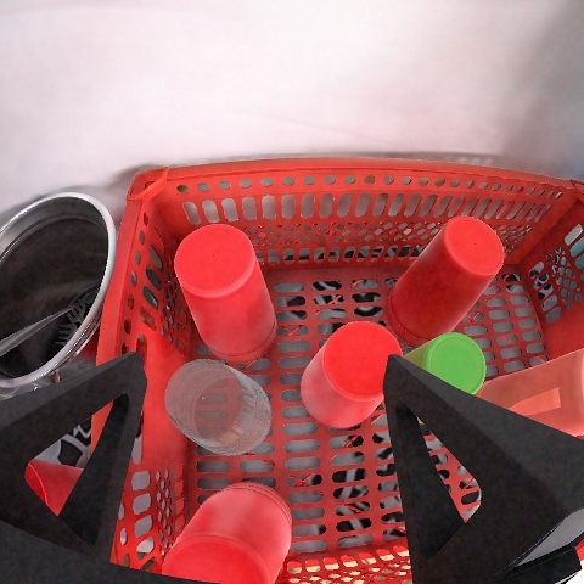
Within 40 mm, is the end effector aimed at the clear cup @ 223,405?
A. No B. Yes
A.

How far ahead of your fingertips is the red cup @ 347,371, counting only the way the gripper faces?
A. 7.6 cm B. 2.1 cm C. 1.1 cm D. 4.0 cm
A.

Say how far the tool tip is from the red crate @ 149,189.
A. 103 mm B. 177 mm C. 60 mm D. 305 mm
B.

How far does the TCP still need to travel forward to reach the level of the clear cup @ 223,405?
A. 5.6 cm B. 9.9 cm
A.

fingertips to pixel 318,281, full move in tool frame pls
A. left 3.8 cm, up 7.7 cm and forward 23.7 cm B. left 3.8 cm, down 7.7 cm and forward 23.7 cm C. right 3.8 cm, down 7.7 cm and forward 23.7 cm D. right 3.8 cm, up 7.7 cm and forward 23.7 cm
C.

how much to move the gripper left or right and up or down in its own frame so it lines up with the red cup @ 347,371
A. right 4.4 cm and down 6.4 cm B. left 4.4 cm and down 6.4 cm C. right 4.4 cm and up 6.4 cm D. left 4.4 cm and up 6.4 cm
A.

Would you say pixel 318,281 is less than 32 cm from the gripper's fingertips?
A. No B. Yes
B.

